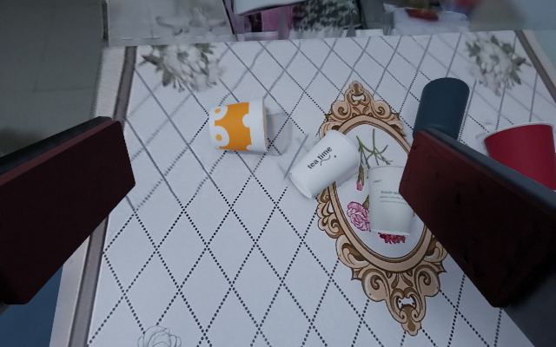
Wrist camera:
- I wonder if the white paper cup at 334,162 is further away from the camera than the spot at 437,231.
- yes
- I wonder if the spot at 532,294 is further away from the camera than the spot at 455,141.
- no
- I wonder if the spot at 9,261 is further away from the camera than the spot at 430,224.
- no
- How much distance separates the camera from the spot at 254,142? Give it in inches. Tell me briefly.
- Estimated at 14.6 in.
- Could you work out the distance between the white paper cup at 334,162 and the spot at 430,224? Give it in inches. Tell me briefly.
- 11.7 in or so.
